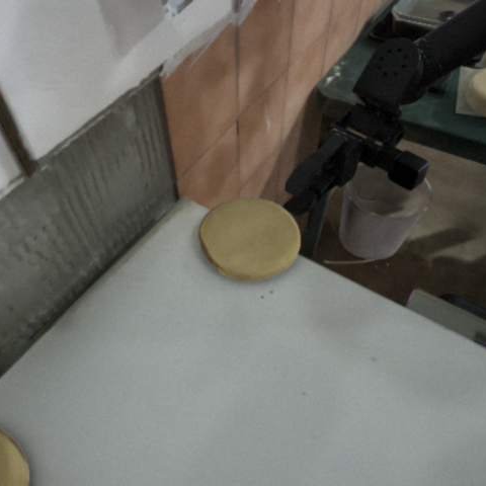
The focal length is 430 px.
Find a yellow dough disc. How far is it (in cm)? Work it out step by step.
Position in the image: (234, 246)
Opposite edges: (199, 239), (300, 239)
Span in the image = 300 - 199 = 101 px
Physical span ~ 14.6 cm
Depth = focal length * physical span / span in the image = 430 * 14.6 / 101 = 62.2 cm
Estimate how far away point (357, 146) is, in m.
0.685
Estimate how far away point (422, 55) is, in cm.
68.6
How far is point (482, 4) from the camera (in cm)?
64.2
